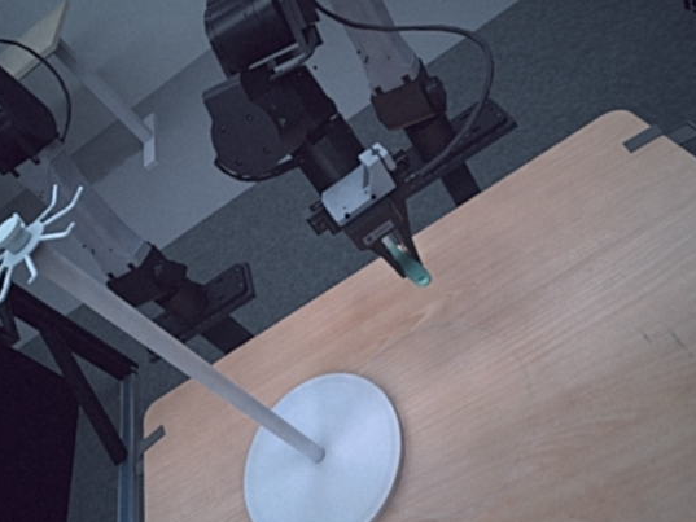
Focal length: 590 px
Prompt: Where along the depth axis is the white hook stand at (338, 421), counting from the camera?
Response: 0.7 m

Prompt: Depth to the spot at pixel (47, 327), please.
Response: 1.7 m

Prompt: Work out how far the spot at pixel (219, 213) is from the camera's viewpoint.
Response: 2.4 m

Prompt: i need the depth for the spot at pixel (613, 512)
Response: 0.5 m

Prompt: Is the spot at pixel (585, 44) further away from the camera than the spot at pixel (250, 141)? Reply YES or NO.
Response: YES

